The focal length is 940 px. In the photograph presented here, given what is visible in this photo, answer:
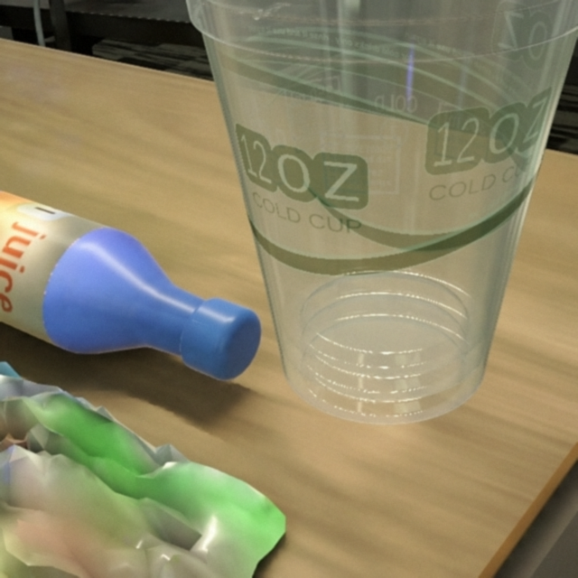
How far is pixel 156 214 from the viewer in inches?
13.25

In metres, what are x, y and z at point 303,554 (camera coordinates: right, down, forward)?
(0.003, 0.054, 0.192)

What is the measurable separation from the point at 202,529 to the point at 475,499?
6.0 cm

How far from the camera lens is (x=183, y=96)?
0.452 metres

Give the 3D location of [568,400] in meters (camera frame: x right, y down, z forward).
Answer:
(0.069, 0.027, 0.233)

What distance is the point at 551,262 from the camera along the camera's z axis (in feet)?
0.966

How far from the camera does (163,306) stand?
0.769 ft

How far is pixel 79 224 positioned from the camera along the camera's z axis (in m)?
0.254

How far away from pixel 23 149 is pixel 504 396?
24.8cm

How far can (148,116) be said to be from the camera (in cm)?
42.9

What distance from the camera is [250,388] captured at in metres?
0.242

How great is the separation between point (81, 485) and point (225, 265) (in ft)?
0.458

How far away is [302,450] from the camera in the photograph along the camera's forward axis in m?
0.220

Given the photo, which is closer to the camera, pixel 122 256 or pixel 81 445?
pixel 81 445

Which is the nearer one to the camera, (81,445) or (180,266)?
(81,445)

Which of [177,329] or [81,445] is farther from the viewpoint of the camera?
[177,329]
